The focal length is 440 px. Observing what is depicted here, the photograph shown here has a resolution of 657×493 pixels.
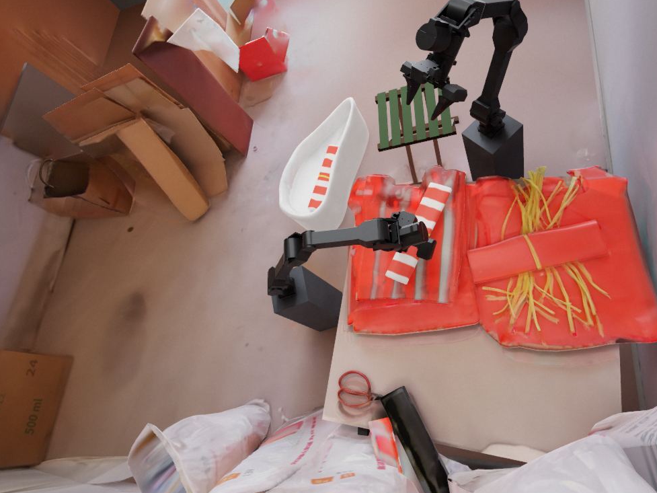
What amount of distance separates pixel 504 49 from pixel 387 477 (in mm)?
1201

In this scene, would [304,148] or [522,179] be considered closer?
[522,179]

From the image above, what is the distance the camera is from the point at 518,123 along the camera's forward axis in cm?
147.7

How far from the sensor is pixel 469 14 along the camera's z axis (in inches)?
39.59

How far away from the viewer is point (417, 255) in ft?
4.202

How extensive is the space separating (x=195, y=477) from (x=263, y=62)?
210.0 centimetres

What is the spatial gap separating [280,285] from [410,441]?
609 mm

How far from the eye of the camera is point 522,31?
1.180m

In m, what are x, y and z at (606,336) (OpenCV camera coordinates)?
(0.722, 0.234, 1.150)

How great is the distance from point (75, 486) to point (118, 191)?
4.939ft

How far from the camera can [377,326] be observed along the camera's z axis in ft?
4.579

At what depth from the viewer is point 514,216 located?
4.430ft

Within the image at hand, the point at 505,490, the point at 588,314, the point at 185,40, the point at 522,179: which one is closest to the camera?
the point at 505,490

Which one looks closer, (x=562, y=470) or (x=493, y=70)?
(x=562, y=470)

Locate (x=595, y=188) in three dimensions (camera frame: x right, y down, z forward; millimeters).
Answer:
(780, -169, 1295)

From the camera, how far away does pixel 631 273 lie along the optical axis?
1.182 meters

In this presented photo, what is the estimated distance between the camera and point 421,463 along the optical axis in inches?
48.35
